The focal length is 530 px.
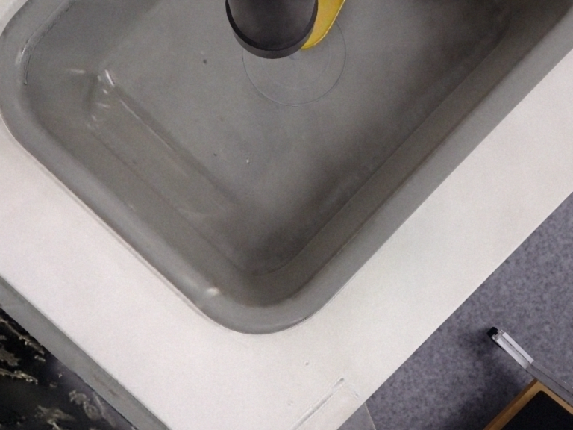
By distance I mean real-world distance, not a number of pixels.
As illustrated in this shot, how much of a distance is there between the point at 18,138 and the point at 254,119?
122 mm

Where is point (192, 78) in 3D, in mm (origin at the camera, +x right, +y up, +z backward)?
(-52, 76, -298)

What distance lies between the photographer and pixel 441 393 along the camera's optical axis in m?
0.907

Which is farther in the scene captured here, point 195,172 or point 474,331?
point 474,331

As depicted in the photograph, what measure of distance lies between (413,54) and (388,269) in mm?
131

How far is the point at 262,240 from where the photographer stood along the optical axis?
0.305 m

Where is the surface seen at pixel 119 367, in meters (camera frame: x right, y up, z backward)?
(-0.076, -0.069, -0.243)

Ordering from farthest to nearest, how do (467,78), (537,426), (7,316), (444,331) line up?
(444,331), (537,426), (467,78), (7,316)

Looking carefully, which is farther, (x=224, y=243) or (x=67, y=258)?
(x=224, y=243)

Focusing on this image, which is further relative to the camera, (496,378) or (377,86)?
(496,378)

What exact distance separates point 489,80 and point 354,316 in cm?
12.5

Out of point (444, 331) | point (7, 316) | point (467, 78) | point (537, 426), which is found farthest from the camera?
point (444, 331)

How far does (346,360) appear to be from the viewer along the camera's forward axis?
244 mm

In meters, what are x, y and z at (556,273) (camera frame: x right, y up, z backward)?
(0.453, -0.098, -0.896)

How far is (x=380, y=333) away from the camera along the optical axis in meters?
0.244

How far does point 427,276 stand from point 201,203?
0.433ft

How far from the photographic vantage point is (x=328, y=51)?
298mm

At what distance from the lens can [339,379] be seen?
0.245m

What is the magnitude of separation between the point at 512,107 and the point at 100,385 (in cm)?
22.0

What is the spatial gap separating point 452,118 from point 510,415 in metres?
0.724

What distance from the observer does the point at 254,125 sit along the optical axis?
0.985 feet

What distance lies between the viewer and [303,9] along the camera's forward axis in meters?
0.128

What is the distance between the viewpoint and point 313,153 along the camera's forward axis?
30.2 cm
